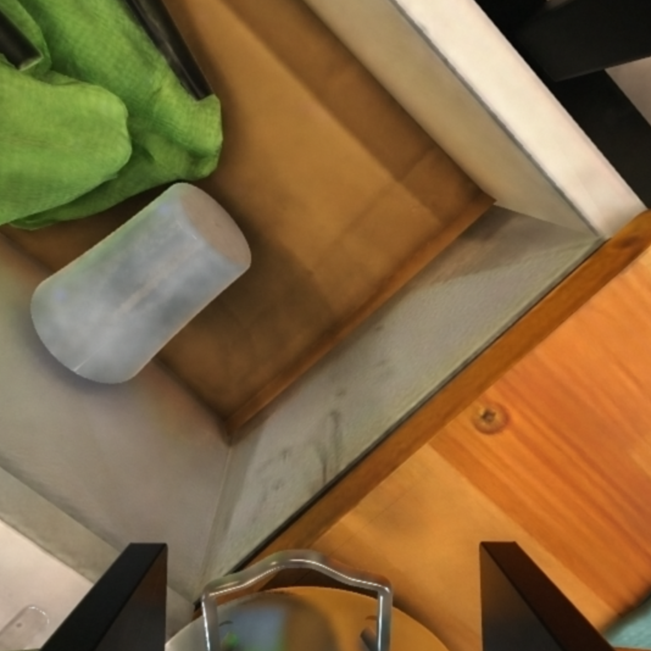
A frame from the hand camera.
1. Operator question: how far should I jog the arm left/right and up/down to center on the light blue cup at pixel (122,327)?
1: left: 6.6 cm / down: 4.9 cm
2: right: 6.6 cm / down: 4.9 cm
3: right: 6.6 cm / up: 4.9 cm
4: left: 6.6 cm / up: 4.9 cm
4
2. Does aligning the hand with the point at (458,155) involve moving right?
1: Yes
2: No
1
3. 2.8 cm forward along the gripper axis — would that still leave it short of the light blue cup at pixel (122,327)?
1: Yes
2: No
1
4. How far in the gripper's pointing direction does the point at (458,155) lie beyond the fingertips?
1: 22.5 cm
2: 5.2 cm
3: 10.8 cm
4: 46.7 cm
2
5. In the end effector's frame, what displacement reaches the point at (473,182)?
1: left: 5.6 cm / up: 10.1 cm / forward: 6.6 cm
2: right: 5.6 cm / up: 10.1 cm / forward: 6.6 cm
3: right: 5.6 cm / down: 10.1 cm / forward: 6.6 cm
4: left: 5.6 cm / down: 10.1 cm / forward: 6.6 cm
2
